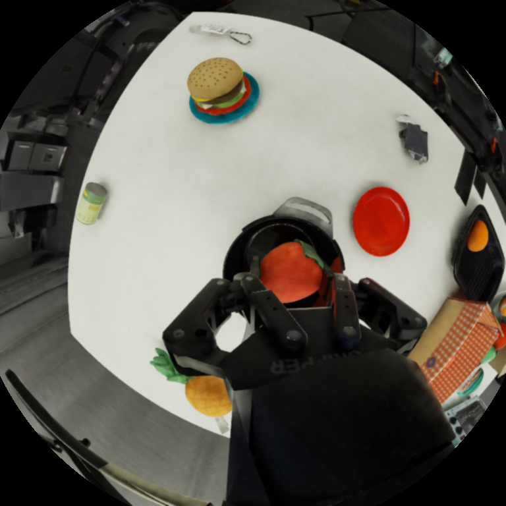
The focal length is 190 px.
In the camera's picture, would you move the gripper up or down to point at the small green can?
Answer: up
For the dark grey wrapped packet at (418,140), what's the left/right correction for the gripper, in cm?
Answer: 21.4 right
End effector frame, image vertical: up or down toward the dark grey wrapped packet at (418,140)?
Answer: up
what's the side-to-side gap from the fingers to the toy hamburger at (214,89)
Answer in cm.
Answer: 7.2 left
